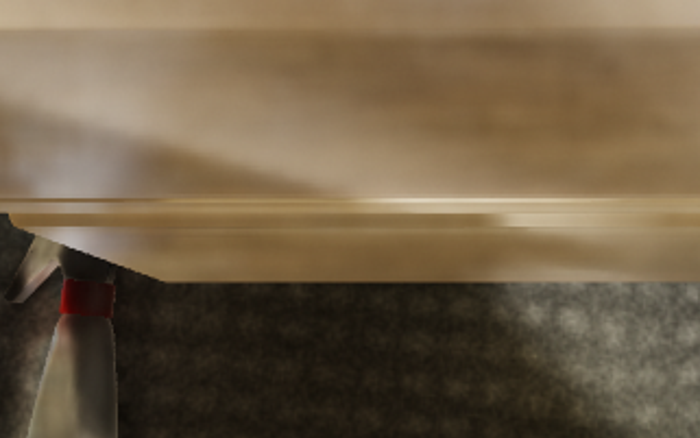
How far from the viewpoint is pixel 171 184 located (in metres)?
0.157

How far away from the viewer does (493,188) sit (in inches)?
6.52

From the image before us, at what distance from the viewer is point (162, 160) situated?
13.5cm

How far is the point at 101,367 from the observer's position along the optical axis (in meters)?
0.503

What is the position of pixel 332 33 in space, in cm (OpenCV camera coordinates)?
(-0.2, -1.7, 7.9)

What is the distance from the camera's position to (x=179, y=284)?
55.2 centimetres

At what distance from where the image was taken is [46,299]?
546 millimetres

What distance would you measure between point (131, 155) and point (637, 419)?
49.7 centimetres

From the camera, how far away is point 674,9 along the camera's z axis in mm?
78

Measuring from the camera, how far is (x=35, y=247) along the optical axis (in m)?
0.511

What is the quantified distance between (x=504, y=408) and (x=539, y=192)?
40.8cm

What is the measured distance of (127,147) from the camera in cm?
12.5

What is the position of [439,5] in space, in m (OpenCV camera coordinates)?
(0.008, -0.019, 0.076)

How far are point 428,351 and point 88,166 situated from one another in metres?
0.437

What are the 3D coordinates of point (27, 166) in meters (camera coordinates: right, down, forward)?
(-0.053, -0.009, 0.139)
